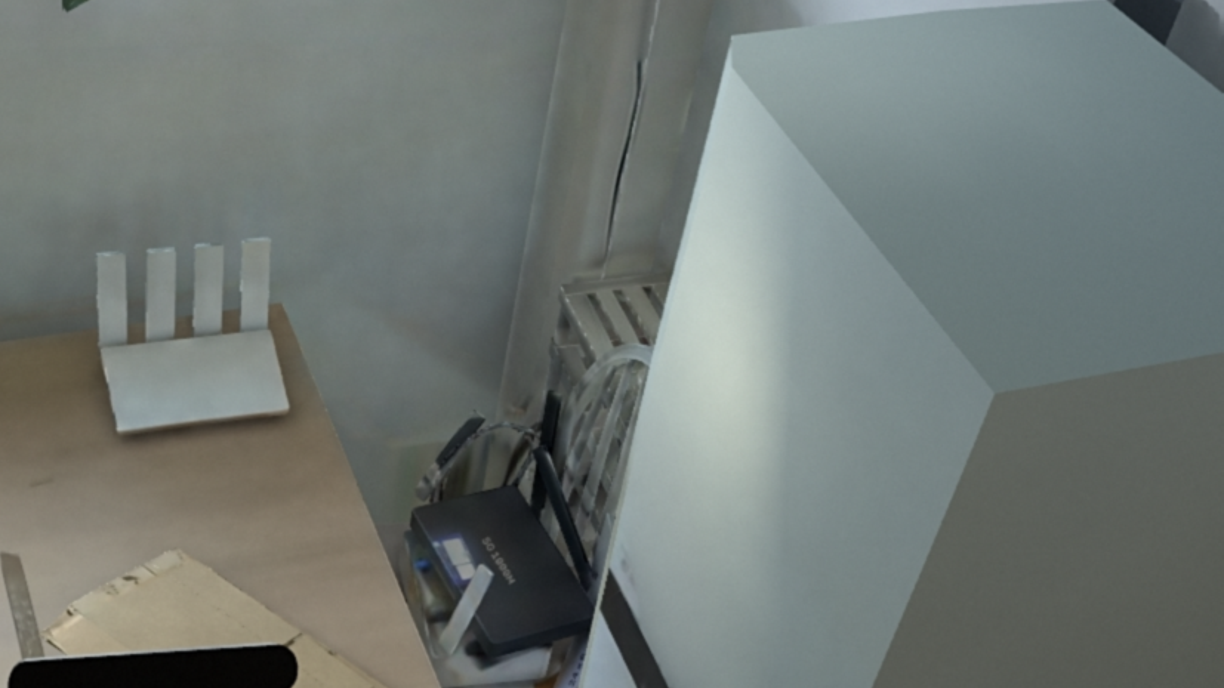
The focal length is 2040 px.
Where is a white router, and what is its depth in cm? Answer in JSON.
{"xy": [172, 370], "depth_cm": 264.0}
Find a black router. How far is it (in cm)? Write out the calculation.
Location: (452, 531)
Edge pixels: (477, 411), (519, 650)
Span in pixels = sqrt((519 - 477)^2 + (650 - 411)^2) = 243 px
Physical span ≈ 33.3 cm
Depth = focal length * physical span / span in pixels = 2040 * 33.3 / 243 = 279.6 cm
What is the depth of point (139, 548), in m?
2.46
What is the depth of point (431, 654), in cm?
266.3
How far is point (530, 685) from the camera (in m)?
2.73
